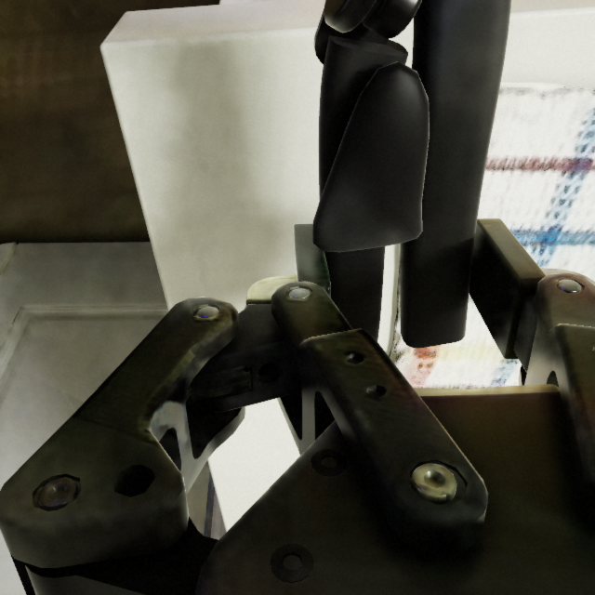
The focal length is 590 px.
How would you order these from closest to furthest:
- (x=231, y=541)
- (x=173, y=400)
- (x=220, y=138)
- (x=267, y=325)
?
(x=231, y=541) → (x=173, y=400) → (x=267, y=325) → (x=220, y=138)

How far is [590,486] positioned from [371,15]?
0.090 m

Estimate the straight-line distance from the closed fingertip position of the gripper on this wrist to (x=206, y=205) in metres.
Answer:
0.077

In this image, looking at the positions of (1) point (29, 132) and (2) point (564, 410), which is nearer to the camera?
(2) point (564, 410)

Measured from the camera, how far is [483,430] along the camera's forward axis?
0.294 ft

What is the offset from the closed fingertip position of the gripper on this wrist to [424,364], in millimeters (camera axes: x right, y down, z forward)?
(29, 43, 93)

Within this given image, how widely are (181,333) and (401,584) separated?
0.195 ft

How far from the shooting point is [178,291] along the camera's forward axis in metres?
0.237

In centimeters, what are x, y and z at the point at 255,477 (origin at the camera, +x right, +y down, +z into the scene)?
(-2.3, 9.7, 31.9)

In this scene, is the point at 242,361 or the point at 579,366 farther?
the point at 242,361

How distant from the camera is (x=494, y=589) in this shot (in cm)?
6.7

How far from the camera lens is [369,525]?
75 millimetres

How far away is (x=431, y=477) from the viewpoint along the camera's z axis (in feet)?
0.236

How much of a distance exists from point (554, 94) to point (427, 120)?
0.088 metres

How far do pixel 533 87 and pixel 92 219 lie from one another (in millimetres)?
1201

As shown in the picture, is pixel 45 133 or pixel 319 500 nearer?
pixel 319 500

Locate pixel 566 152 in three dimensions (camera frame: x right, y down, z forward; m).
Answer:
(0.091, -0.049, 0.201)

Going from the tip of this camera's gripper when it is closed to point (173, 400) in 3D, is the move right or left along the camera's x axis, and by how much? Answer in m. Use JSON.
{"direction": "left", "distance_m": 0.048}

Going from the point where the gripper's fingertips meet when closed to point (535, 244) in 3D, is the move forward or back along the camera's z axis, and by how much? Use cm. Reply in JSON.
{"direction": "forward", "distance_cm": 5.6}

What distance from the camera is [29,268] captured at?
1.198m

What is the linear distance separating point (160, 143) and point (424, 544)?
0.163 meters

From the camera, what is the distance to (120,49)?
0.585ft

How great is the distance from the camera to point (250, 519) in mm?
76

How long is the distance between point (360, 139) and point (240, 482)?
0.241 m

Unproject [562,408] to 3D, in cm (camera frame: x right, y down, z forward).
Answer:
(4.2, 1.8, 9.4)

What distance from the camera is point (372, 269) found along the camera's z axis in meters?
0.159

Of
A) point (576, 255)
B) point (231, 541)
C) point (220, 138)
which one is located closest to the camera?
point (231, 541)
